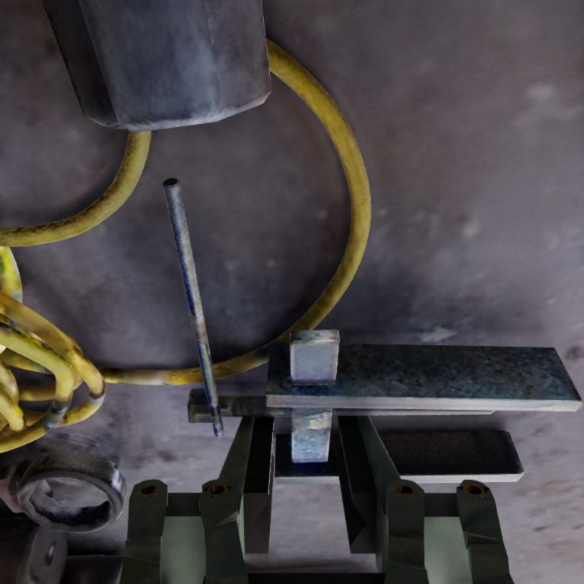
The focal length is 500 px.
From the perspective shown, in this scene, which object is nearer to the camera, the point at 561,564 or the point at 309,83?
the point at 309,83

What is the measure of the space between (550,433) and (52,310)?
217mm

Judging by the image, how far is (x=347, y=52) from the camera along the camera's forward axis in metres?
0.133

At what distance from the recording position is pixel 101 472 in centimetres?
21.0

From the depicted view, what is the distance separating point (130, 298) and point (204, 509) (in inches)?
3.18

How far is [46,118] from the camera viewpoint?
0.143m

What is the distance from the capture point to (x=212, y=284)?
0.582 ft

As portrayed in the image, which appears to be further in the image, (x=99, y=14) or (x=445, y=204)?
(x=445, y=204)

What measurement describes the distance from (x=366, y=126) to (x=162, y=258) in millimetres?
80

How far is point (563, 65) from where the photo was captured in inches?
5.28

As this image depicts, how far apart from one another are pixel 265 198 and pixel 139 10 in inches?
2.95

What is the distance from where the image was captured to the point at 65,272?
0.175 metres

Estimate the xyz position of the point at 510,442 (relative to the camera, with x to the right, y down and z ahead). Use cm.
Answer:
(9.5, 6.5, 21.6)

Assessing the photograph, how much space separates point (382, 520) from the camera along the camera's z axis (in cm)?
14.1

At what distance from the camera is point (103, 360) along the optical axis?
20.0 cm

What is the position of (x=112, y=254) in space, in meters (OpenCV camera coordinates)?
(-0.061, -0.013, 0.170)
